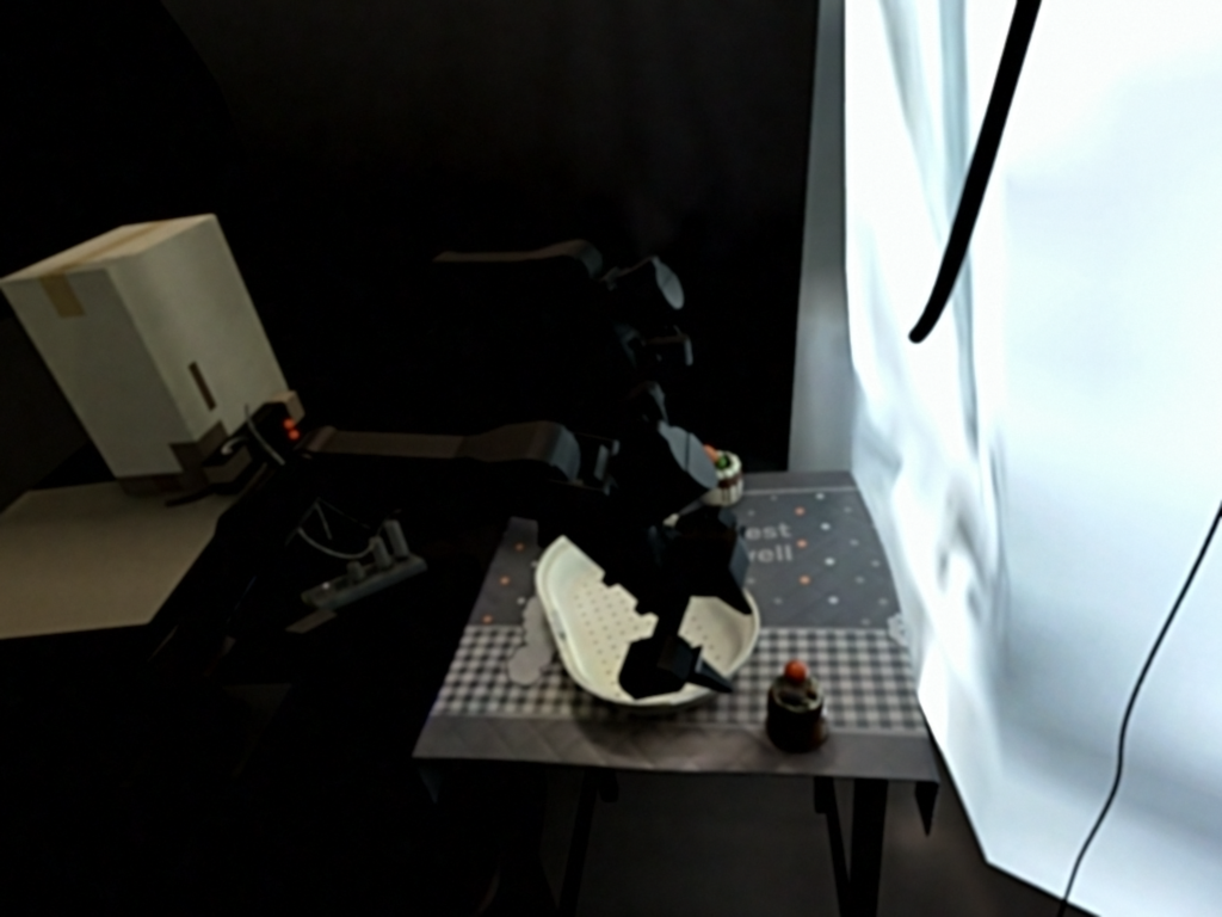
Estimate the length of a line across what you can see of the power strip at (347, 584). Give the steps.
True size ≈ 21.2 cm
Endpoints: (312, 608), (406, 545)
Size in pixels = √((406 - 312)² + (608 - 545)²) = 113 px
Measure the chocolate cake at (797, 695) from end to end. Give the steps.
True size ≈ 8.9 cm
Endpoints: (797, 660), (797, 753)
Size in pixels = 753 - 660 = 93 px
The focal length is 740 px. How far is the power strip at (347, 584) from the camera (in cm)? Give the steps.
Depth = focal length × true size / size in pixels = 740 × 21.2 / 113 = 138.8 cm
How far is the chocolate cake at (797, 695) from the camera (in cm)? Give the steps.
Depth = focal length × true size / size in pixels = 740 × 8.9 / 93 = 70.8 cm
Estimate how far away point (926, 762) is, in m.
0.682
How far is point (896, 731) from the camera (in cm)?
71.1
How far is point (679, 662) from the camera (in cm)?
56.9
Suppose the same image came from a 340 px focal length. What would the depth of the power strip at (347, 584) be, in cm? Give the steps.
Depth = focal length × true size / size in pixels = 340 × 21.2 / 113 = 63.8 cm
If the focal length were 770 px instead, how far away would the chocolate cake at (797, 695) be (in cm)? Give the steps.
Depth = focal length × true size / size in pixels = 770 × 8.9 / 93 = 73.7 cm
